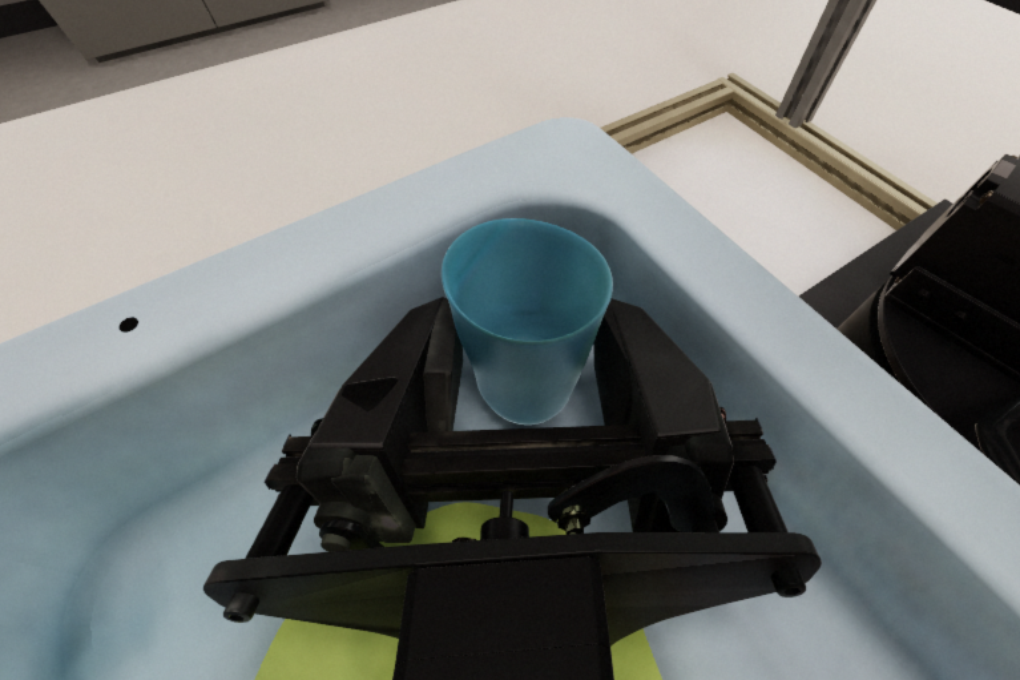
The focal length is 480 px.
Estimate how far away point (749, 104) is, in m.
0.378
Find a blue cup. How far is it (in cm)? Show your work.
Location: (510, 277)
Endpoints: (481, 396), (548, 223)
Size in pixels = √((548 - 481)² + (396 - 223)²) = 186 px
True size ≈ 4.9 cm
Distance from the camera = focal length · true size / size in pixels = 480 · 4.9 / 186 = 12.6 cm
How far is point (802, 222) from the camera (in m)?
0.328
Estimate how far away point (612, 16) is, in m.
0.495
